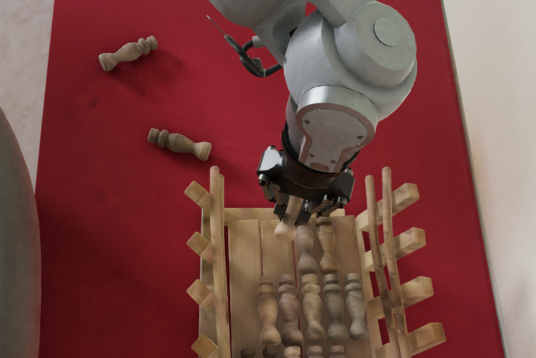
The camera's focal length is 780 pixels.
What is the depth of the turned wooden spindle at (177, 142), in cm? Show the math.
Actual size ~ 7.7 cm
Edge pixels: (148, 134), (209, 152)
Size in the image = sqrt((209 - 148)**2 + (152 - 134)**2) = 64 px
Distance from the camera = focal length * actual size / size in the image = 780 * 7.7 / 64 = 93.8 cm
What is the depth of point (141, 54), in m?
1.01
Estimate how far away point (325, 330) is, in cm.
85.2
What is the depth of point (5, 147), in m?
0.71
